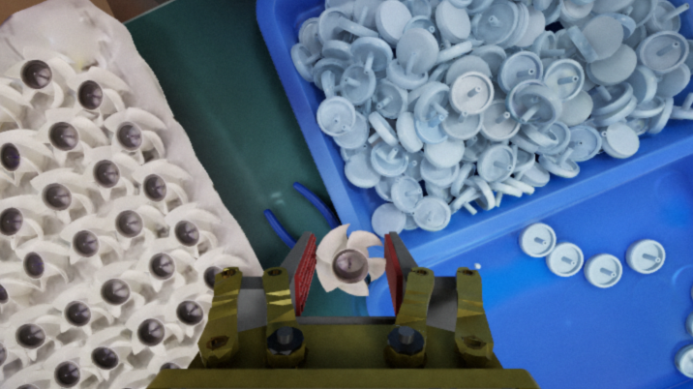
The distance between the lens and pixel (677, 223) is twenty-seven centimetres.
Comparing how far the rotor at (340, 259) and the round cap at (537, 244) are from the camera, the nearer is the rotor.
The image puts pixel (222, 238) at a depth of twenty-six centimetres.
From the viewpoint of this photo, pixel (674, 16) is twenty-three centimetres away.
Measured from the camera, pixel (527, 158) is twenty-five centimetres away.
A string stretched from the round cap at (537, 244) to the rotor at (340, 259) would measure twenty centimetres.
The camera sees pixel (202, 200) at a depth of twenty-five centimetres.
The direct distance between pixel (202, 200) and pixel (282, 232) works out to seven centimetres.
